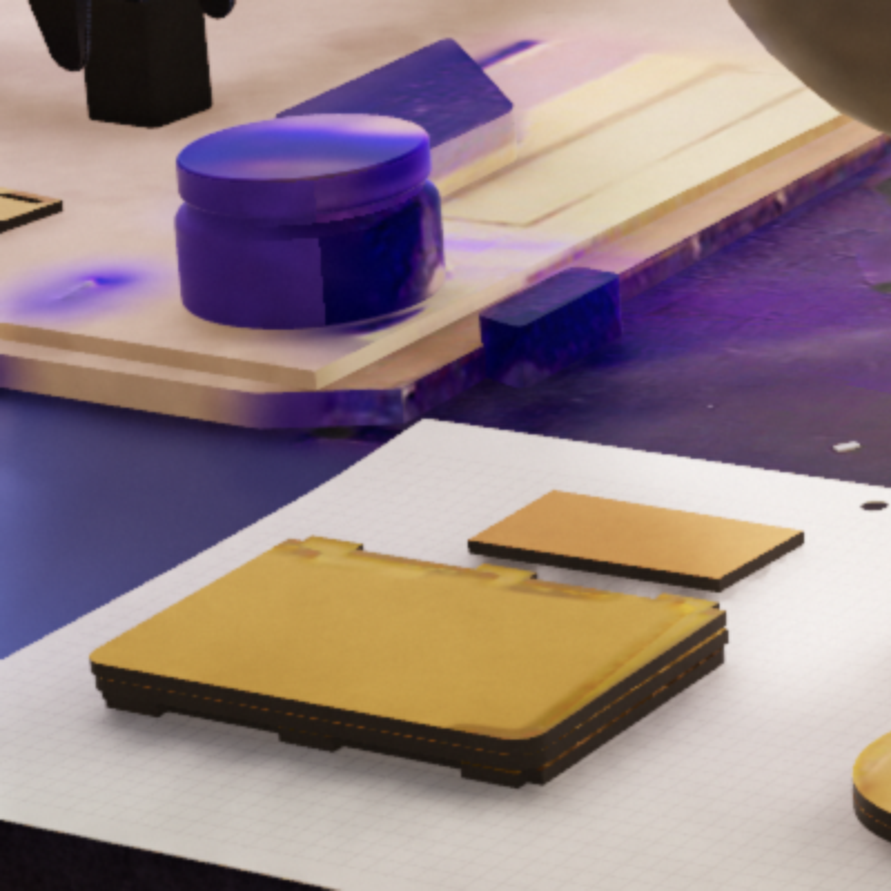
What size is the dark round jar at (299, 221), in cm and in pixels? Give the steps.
Actual span ~ 6.1 cm
Edge pixels: (176, 233), (440, 209)
Apparent span = sqrt((440 - 176)**2 + (233 - 209)**2) = 265 px
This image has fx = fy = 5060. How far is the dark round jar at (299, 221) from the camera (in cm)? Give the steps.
Distance = focal length * actual span / apparent span = 5060 * 6.1 / 265 = 116.5 cm
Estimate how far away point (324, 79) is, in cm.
137.2
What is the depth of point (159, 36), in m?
1.327
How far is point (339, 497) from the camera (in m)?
1.076
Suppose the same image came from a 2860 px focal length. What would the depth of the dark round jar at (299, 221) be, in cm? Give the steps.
Distance = focal length * actual span / apparent span = 2860 * 6.1 / 265 = 65.8 cm
